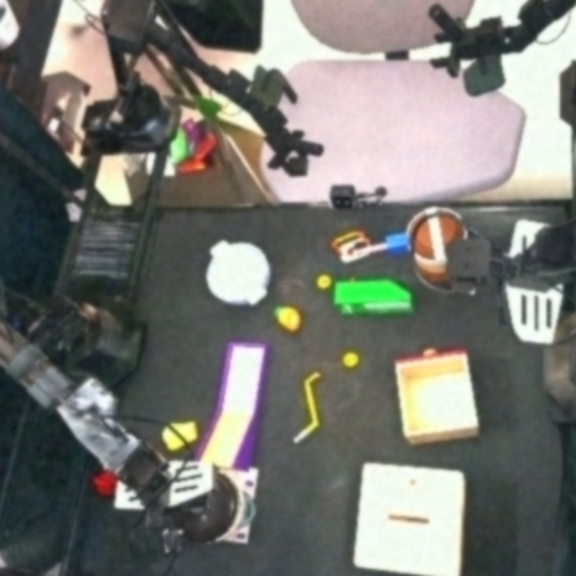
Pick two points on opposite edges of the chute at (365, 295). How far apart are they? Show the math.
Actual size: about 13.1 cm
Opposite edges: (335, 296), (410, 294)
Size in pixels = sqrt((410 - 335)^2 + (296 - 294)^2) = 75 px
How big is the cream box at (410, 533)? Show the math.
Actual size: about 14.7 cm
Opposite edges: (407, 573), (416, 467)
Size in pixels = sqrt((416 - 407)^2 + (573 - 467)^2) = 106 px
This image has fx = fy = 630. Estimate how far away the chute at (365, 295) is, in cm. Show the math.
Depth = focal length * actual size / size in pixels = 630 * 13.1 / 75 = 110.0 cm
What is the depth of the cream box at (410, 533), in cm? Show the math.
Depth = focal length * actual size / size in pixels = 630 * 14.7 / 106 = 87.4 cm
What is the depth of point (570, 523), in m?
0.966
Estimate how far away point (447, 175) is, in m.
1.526
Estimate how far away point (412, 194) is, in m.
1.533
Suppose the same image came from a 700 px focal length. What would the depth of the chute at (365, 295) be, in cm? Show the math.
Depth = focal length * actual size / size in pixels = 700 * 13.1 / 75 = 122.3 cm
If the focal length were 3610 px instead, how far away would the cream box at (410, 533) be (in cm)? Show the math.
Depth = focal length * actual size / size in pixels = 3610 * 14.7 / 106 = 500.6 cm
